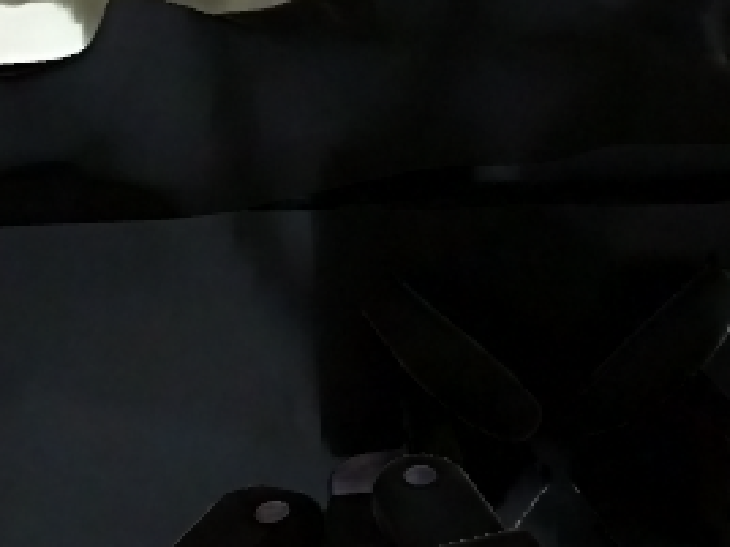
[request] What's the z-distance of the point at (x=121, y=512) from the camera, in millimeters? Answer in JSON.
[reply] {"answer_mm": 173}
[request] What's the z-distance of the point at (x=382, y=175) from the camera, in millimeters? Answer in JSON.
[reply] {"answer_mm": 160}
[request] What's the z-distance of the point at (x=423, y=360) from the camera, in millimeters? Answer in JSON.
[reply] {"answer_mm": 148}
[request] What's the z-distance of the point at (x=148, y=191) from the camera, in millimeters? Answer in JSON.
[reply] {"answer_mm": 169}
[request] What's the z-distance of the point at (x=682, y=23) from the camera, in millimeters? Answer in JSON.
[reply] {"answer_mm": 191}
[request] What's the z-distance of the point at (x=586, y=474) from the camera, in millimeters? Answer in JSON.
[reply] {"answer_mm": 159}
